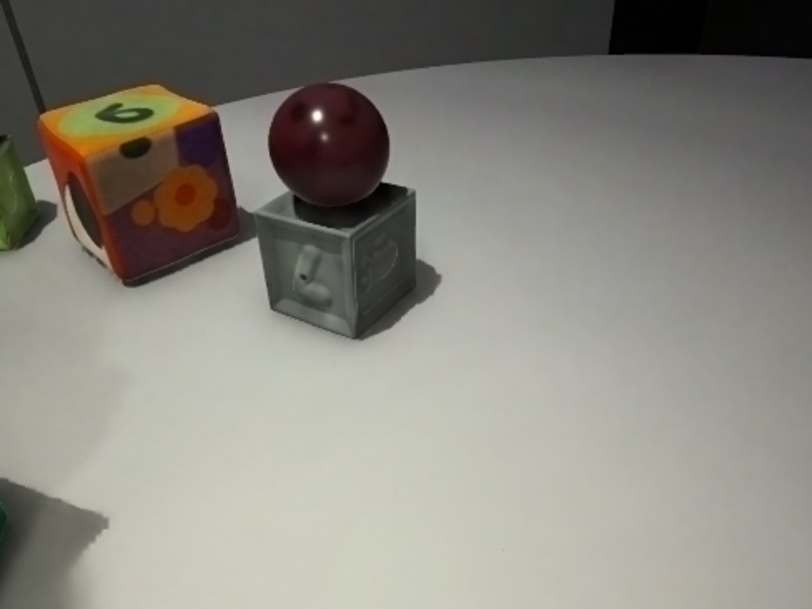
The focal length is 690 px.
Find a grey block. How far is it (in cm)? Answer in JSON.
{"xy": [305, 258], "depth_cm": 31.0}
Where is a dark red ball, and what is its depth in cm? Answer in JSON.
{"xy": [350, 135], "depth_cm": 27.7}
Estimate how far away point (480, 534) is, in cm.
22.6
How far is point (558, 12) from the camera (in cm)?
117.4
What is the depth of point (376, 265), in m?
0.315
